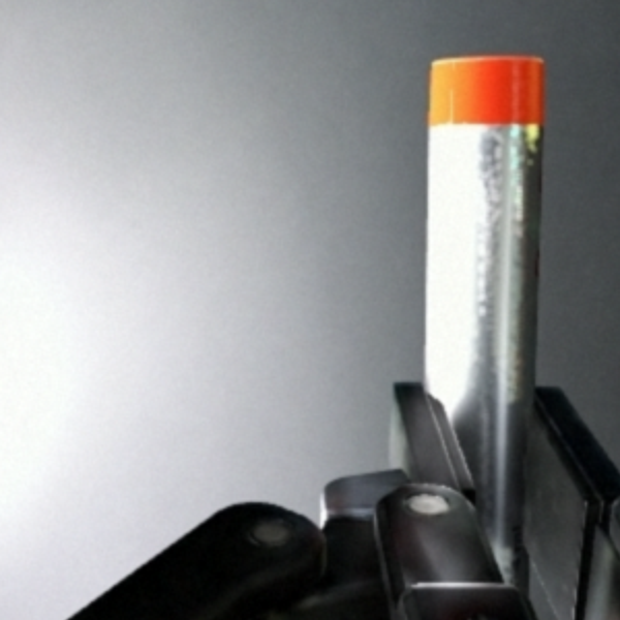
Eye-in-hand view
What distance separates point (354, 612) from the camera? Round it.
The camera is 12 centimetres from point (354, 612).

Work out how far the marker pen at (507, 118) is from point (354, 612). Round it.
Estimated: 7 centimetres.

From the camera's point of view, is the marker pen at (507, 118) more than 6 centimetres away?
yes

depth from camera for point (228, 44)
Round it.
Close to 32 centimetres.

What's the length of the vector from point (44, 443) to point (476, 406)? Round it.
The distance is about 25 centimetres.

